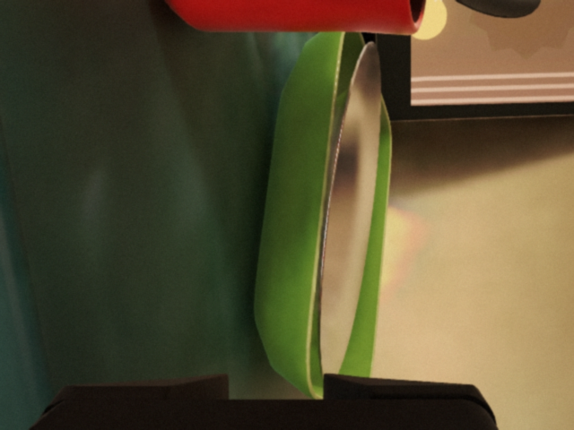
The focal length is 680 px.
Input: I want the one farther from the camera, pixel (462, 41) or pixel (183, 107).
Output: pixel (462, 41)
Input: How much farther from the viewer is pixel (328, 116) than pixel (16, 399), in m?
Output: 0.144
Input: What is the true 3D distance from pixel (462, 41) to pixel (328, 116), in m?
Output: 0.230
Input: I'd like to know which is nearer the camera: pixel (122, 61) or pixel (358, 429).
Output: pixel (358, 429)
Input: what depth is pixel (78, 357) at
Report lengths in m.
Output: 0.211
